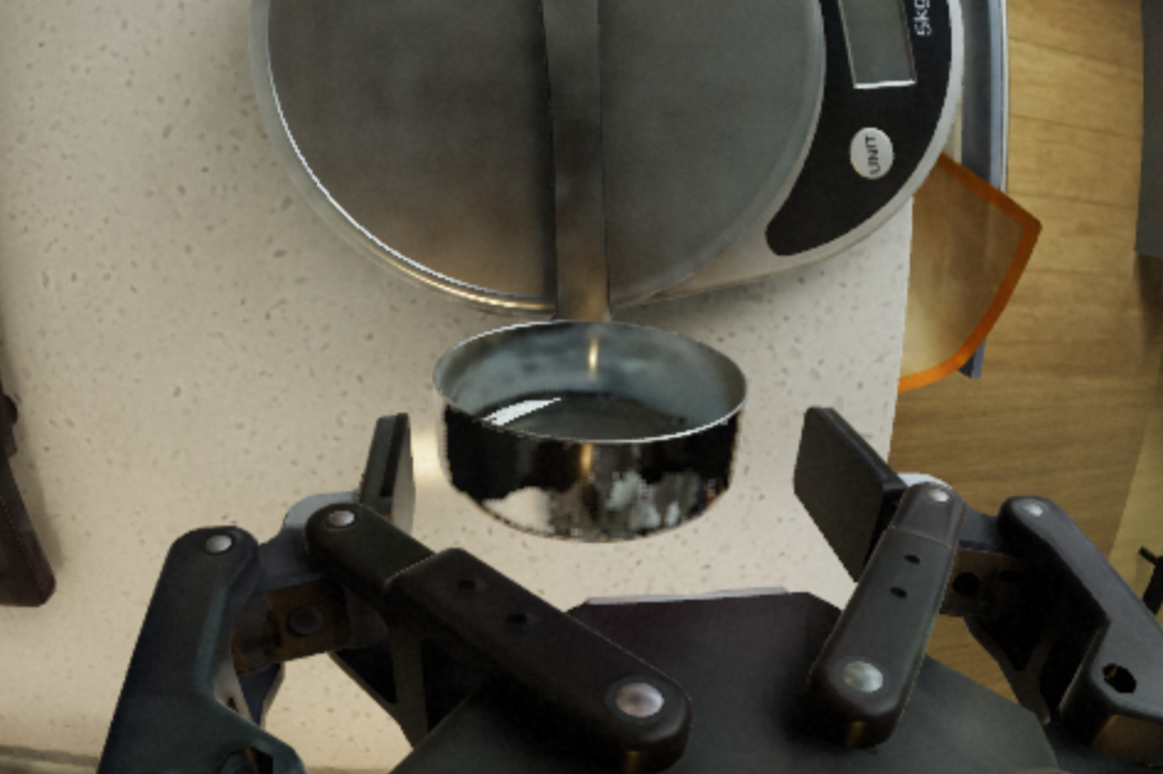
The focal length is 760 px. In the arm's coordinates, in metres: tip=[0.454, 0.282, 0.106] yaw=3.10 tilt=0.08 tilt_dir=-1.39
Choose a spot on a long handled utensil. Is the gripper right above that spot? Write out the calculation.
Long handled utensil: at (524, 426)
Spot straight below the gripper: (590, 389)
Gap right in the picture ≈ -0.018 m
Gap up in the picture ≈ -0.006 m
Picture right, in the arm's axes = (cos(yaw), sin(yaw)) = (cos(3.10), sin(3.10)) = (-0.999, 0.042)
Picture up, in the arm's axes = (-sin(yaw), cos(yaw)) = (-0.042, -0.999)
Move = gap right × picture right + gap up × picture up = -0.018 × (-0.999, 0.042) + (-0.006) × (-0.042, -0.999) = (0.018, 0.005) m
Target = tip + move = (0.454, 0.282) + (0.018, 0.005) = (0.472, 0.287) m
Distance to move = √(0.018² + 0.005²) = 0.019 m
Lined up (within 0.02 m)? 0.019 < 0.02, so yes
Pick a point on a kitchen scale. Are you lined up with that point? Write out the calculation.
Kitchen scale: at (714, 25)
Spot straight below the gripper: (590, 389)
Gap right in the picture ≈ 0.030 m
Gap up in the picture ≈ 0.093 m
Picture right, in the arm's axes = (cos(yaw), sin(yaw)) = (cos(3.10), sin(3.10)) = (-0.999, 0.042)
Picture up, in the arm's axes = (-sin(yaw), cos(yaw)) = (-0.042, -0.999)
Move = gap right × picture right + gap up × picture up = 0.030 × (-0.999, 0.042) + 0.093 × (-0.042, -0.999) = (-0.034, -0.092) m
Target = tip + move = (0.454, 0.282) + (-0.034, -0.092) = (0.420, 0.190) m
Distance to move = √((-0.034)² + (-0.092)²) = 0.098 m
Lined up (within 0.02 m)? 0.098 ≥ 0.02, so no
